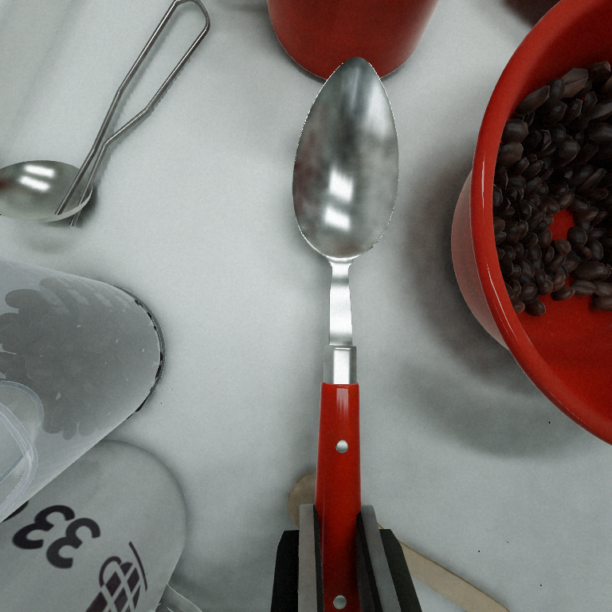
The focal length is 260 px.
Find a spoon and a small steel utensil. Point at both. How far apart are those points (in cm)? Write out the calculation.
Spoon: pixel (347, 177), depth ≈ 10.2 cm
Small steel utensil: pixel (49, 185), depth ≈ 12.2 cm
Difference across the image ≈ 13.8 cm
Depth difference = 12.2 - 10.2 = 2.0 cm
Straight-line distance = √(difference across the image² + depth difference²) = √(13.8² + 2.0²) = 13.9 cm
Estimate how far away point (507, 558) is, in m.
0.132
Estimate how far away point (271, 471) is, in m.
0.127
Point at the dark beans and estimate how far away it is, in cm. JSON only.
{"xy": [549, 253], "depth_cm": 12.4}
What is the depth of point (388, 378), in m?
0.130
